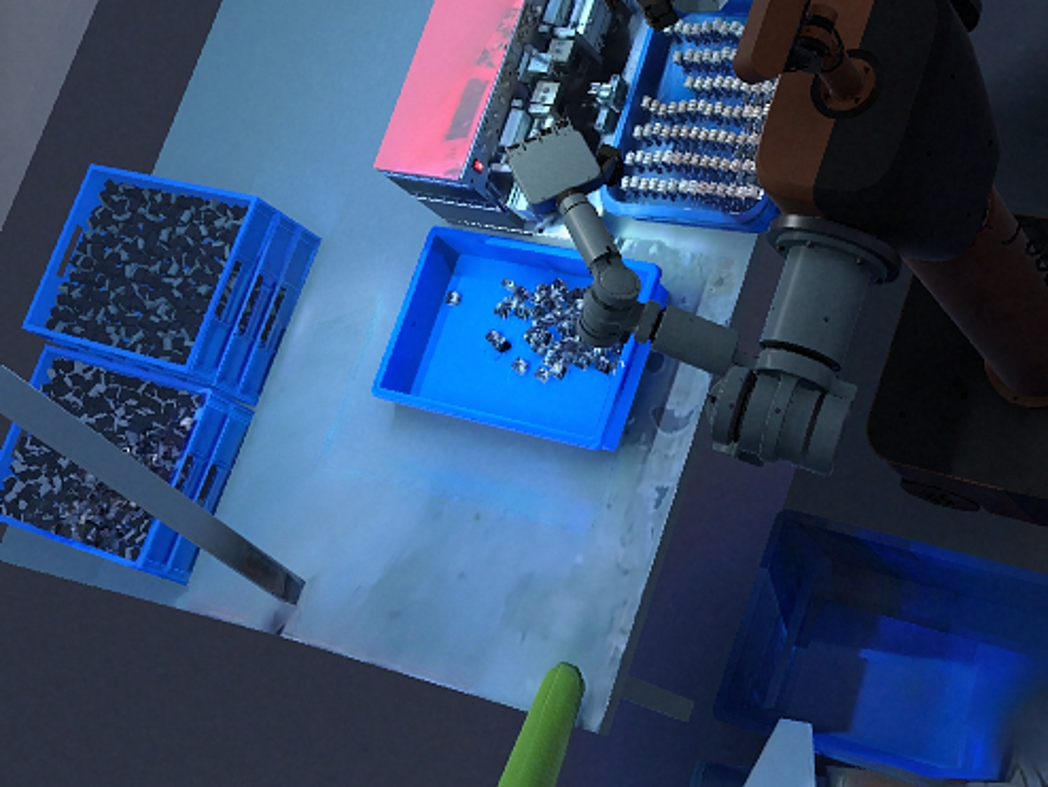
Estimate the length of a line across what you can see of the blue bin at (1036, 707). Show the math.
True size ≈ 34.6 cm
Opposite edges: (893, 778), (963, 553)
Size in pixels = √((963 - 893)² + (778 - 553)²) = 236 px
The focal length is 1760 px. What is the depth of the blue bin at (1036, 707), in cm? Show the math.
Distance from the camera = focal length × true size / size in pixels = 1760 × 34.6 / 236 = 258.0 cm
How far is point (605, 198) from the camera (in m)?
2.707
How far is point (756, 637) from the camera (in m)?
2.743
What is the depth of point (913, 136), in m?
2.013
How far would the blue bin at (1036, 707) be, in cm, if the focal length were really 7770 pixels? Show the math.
Distance from the camera = focal length × true size / size in pixels = 7770 × 34.6 / 236 = 1139.2 cm
